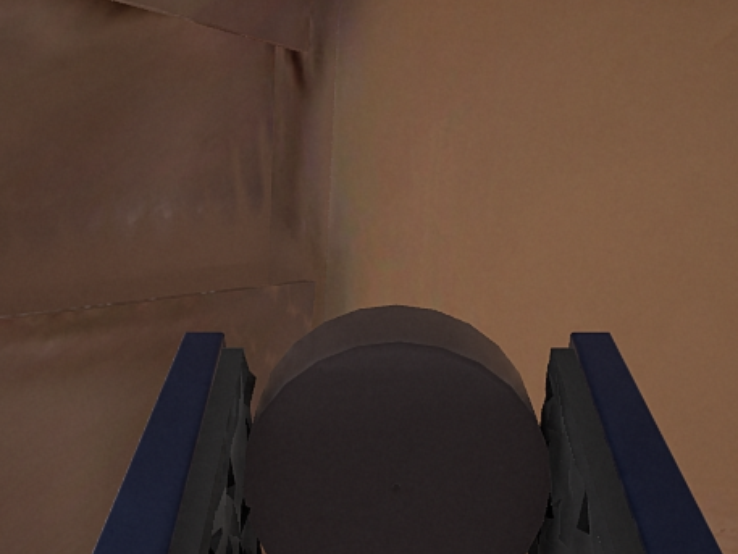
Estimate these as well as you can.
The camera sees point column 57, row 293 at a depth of 10.0 in.
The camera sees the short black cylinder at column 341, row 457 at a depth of 3.4 in.
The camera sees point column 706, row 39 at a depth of 13.7 in.
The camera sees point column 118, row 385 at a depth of 10.3 in.
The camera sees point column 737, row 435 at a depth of 14.0 in.
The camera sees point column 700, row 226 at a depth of 13.9 in.
